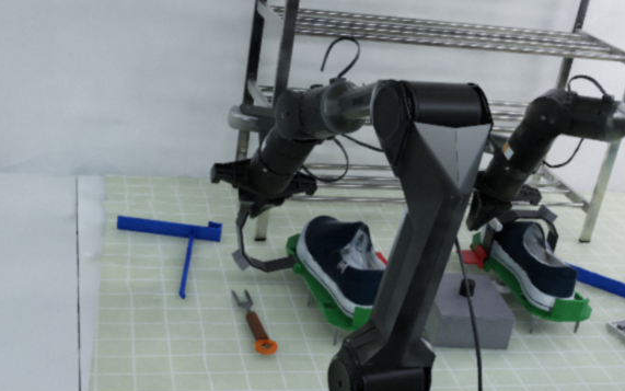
From where this photo was taken, how far away is the navy canvas shoe at column 544, row 285?
The camera is 1.26m from the navy canvas shoe at column 544, row 285.

Camera-to-point column 219, row 264 range?
Roughly 1.37m.

What's the camera depth reading for the green platform at column 578, row 307?
Maybe 1.26m.

Quick one: point column 294, row 292 or point column 305, row 1, which is farther out from the camera?
Farther: point column 305, row 1

